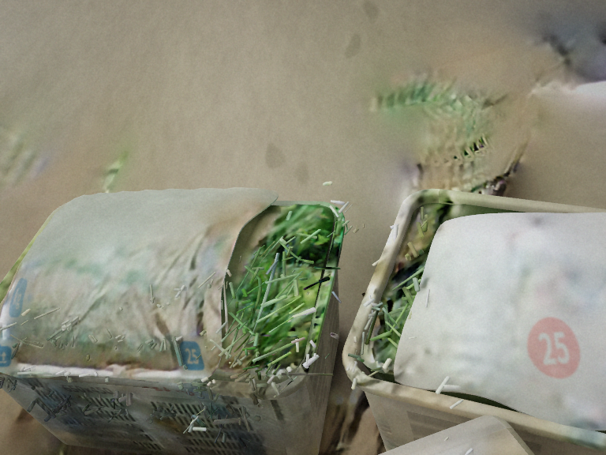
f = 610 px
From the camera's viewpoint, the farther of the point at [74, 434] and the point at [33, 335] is the point at [74, 434].
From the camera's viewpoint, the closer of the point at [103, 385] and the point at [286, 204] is the point at [103, 385].
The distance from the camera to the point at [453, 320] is 894 mm.
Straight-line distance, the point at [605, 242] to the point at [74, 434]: 1054 mm.
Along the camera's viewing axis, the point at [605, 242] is 943 mm out.
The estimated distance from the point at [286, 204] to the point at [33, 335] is 524 mm.
